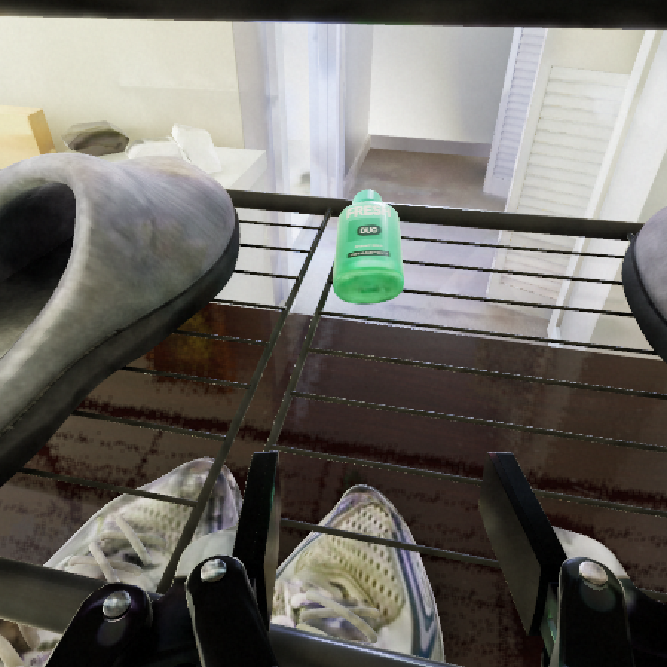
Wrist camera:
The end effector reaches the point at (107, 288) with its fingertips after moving 10.3 cm to the left, 2.7 cm up and 7.1 cm forward.
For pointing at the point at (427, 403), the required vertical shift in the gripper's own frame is down.
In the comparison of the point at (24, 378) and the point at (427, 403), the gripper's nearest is the point at (24, 378).
